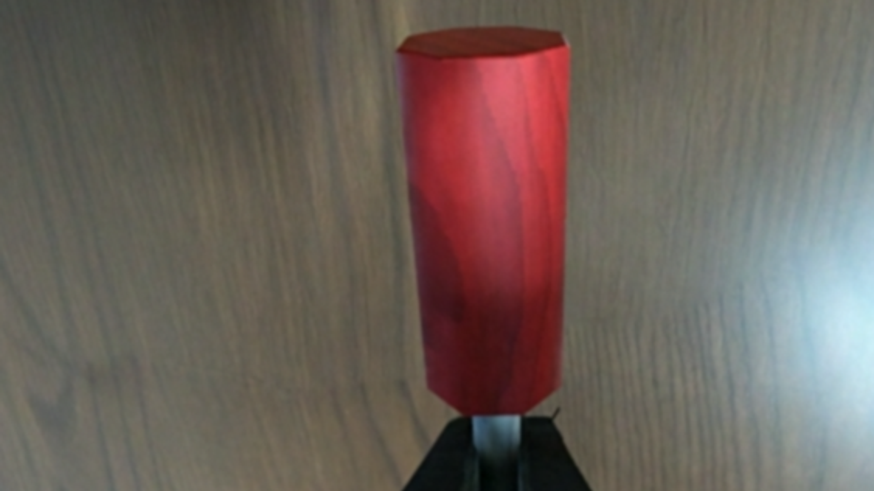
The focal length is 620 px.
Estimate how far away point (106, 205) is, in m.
0.322
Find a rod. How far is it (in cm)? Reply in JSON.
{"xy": [495, 235], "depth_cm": 6.0}
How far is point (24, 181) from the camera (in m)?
0.331
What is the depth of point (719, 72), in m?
0.227
